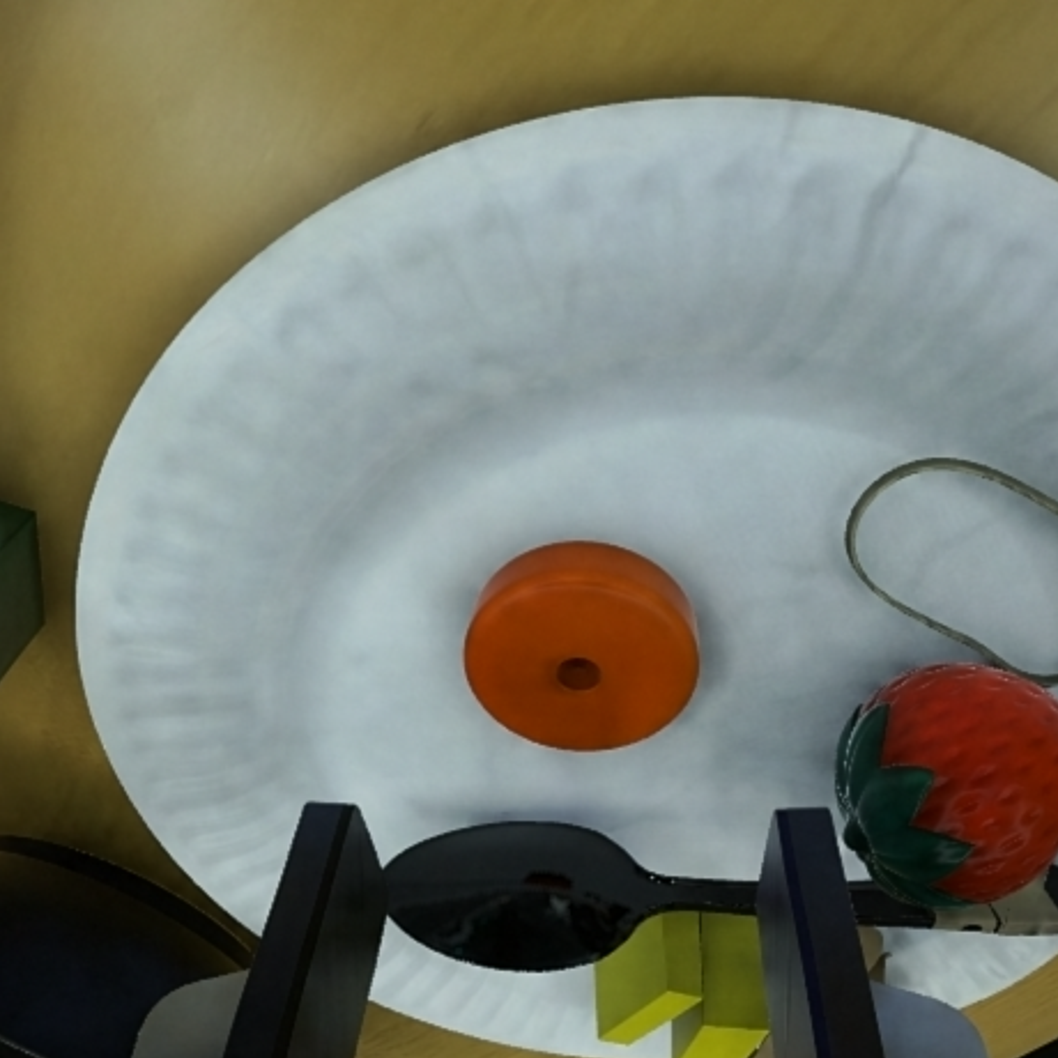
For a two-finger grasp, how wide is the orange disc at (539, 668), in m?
roughly 0.035 m
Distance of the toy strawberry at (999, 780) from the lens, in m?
roughly 0.112 m
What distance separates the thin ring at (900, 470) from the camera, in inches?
roughly 4.6 in
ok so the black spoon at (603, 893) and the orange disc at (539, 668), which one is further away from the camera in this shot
the black spoon
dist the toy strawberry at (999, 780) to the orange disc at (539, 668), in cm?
roughly 7.1 cm
